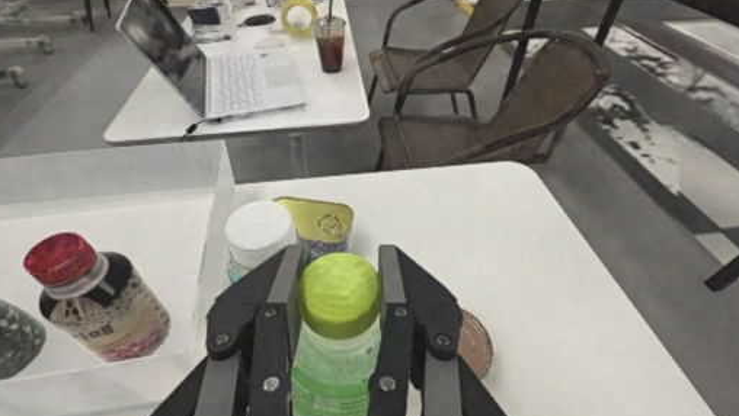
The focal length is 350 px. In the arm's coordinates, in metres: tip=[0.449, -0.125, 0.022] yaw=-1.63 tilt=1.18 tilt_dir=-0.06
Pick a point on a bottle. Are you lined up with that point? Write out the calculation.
Bottle: at (98, 312)
Going straight down, the gripper lands at: (342, 280)
Offset right in the picture ~ -0.186 m
Offset up in the picture ~ 0.046 m, ignoring height (the point only appears below the landing spot because of the viewpoint)
Picture right, in the arm's axes = (cos(yaw), sin(yaw)) = (cos(-1.63), sin(-1.63)) = (-0.059, -0.998)
Picture up, in the arm's axes = (-sin(yaw), cos(yaw)) = (0.998, -0.059)
Move = offset right * picture right + offset up * picture up = -0.186 * (-0.059, -0.998) + 0.046 * (0.998, -0.059) = (0.057, 0.183) m
Target = tip + move = (0.449, -0.125) + (0.057, 0.183) = (0.506, 0.058) m
Length of the move = sqrt(0.057**2 + 0.183**2) = 0.192 m
Lined up (within 0.02 m)? 0.192 >= 0.02, so no
